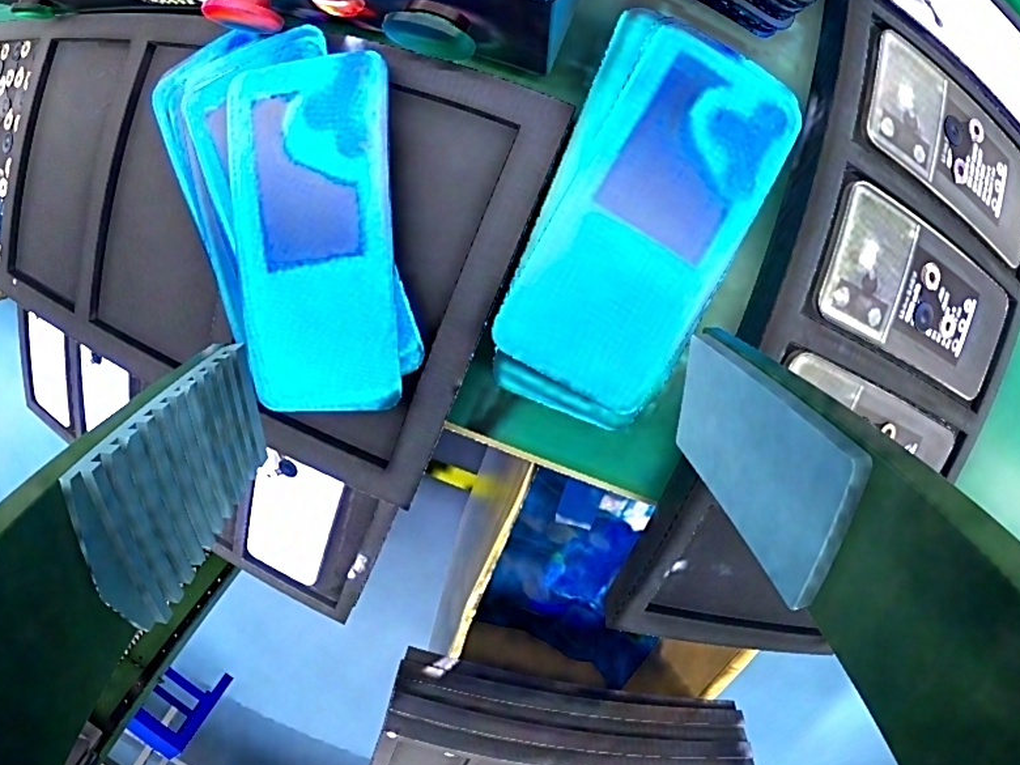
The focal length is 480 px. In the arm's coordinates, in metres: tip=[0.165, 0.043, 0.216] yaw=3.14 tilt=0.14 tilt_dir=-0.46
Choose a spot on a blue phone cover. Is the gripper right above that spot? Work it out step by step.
Blue phone cover: at (321, 281)
Where the gripper would land: (508, 284)
Gap right in the image ≈ -0.078 m
Gap up in the image ≈ 0.010 m
Image right, in the arm's axes = (cos(yaw), sin(yaw)) = (cos(3.14), sin(3.14)) = (-1.000, 0.002)
Image up, in the arm's axes = (-sin(yaw), cos(yaw)) = (-0.002, -1.000)
Move = gap right × image right + gap up × image up = -0.078 × (-1.000, 0.002) + 0.010 × (-0.002, -1.000) = (0.078, -0.010) m
New position = tip + move = (0.165, 0.043) + (0.078, -0.010) = (0.243, 0.033) m
Length of the move = √(0.078² + (-0.010)²) = 0.079 m
Lined up (within 0.02 m)? 0.079 ≥ 0.02, so no
